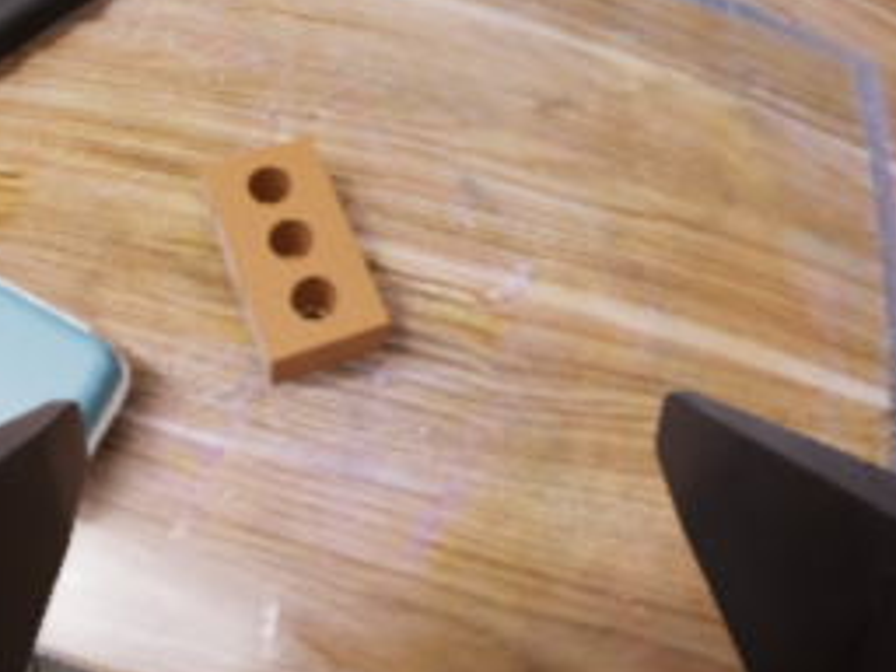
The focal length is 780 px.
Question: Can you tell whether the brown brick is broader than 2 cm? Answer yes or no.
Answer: Yes

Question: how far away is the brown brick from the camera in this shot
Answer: 32.8 cm

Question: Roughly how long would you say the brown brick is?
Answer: 10.3 cm

